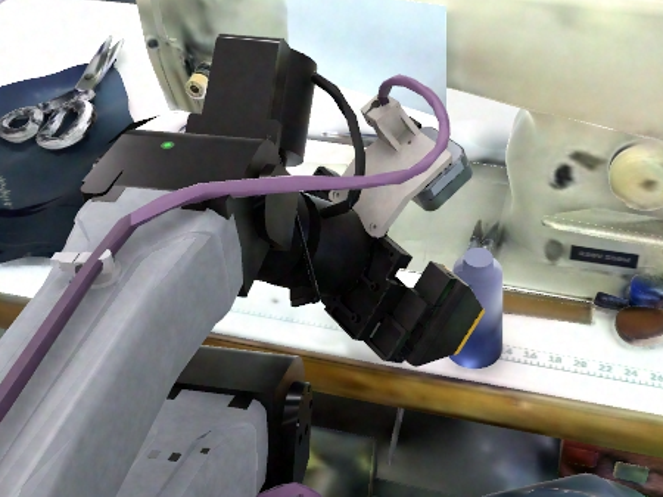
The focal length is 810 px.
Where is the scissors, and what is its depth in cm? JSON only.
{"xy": [80, 95], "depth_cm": 96.0}
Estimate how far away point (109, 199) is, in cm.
33.1
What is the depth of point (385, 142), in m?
0.52
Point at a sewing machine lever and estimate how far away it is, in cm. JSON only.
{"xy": [662, 232], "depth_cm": 67.4}
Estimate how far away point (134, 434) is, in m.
0.28
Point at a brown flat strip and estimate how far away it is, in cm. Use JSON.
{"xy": [560, 313], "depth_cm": 69.7}
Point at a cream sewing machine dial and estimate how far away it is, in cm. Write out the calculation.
Pixel: (644, 179)
Edge pixels: (646, 138), (646, 210)
Apparent span = 210 - 138 = 72 px
Physical span ≈ 6.0 cm
Depth = focal length · physical span / apparent span = 810 · 6.0 / 72 = 67.5 cm
